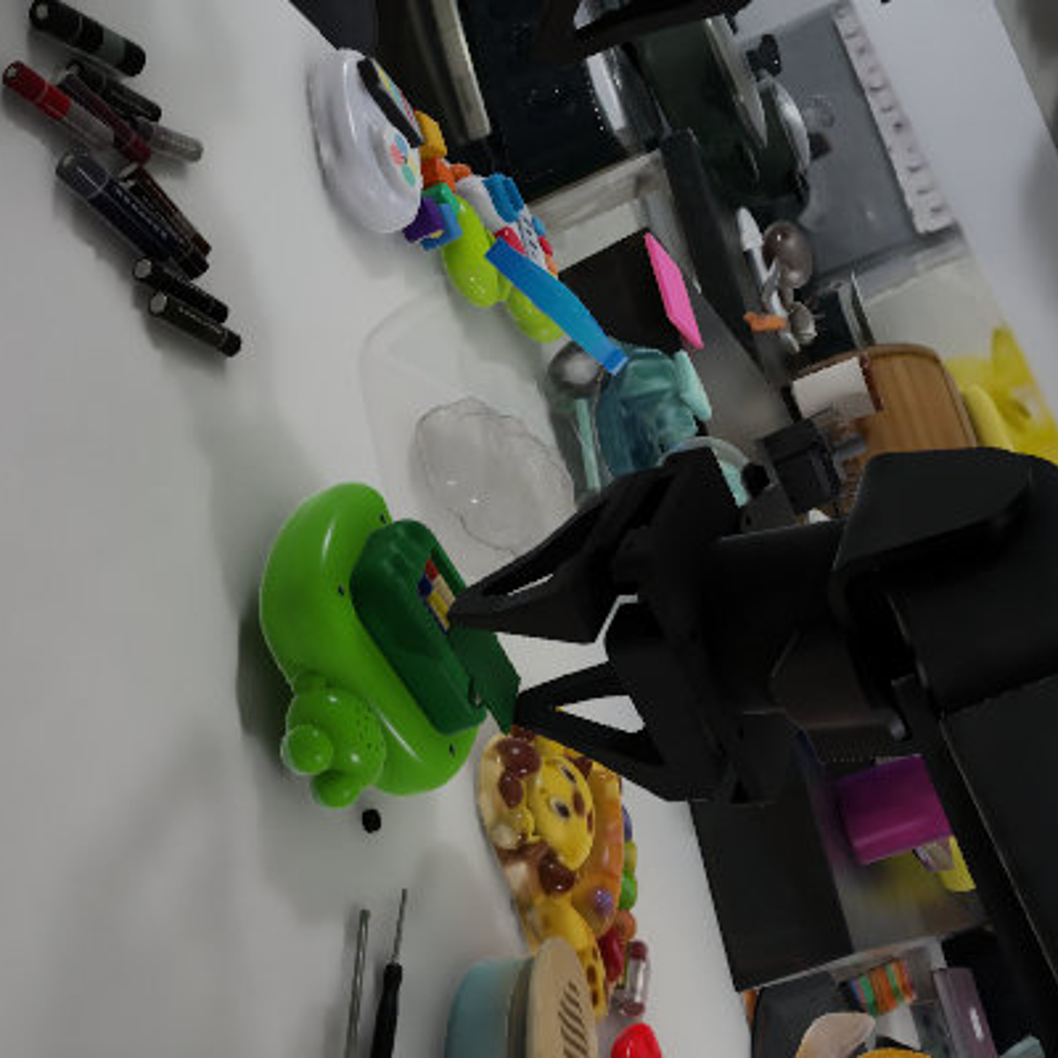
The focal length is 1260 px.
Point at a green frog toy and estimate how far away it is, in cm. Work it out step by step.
Position in the image: (387, 649)
Edges: (344, 481), (393, 795)
Size in pixels = sqrt((393 - 344)**2 + (795 - 481)**2) = 318 px
Actual size ~ 12.4 cm
Depth = focal length * actual size / size in pixels = 1260 * 12.4 / 318 = 49.1 cm
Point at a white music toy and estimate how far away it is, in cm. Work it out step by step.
Position in the image: (398, 152)
Edges: (349, 50), (413, 242)
Size in pixels = sqrt((413 - 349)**2 + (242 - 50)**2) = 202 px
Actual size ~ 10.8 cm
Depth = focal length * actual size / size in pixels = 1260 * 10.8 / 202 = 67.4 cm
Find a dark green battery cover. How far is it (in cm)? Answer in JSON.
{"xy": [501, 691], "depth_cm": 45.5}
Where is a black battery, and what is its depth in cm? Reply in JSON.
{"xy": [109, 88], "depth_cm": 48.9}
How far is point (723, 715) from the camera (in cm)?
38.3
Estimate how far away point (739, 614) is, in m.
0.373
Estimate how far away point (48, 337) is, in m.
0.421
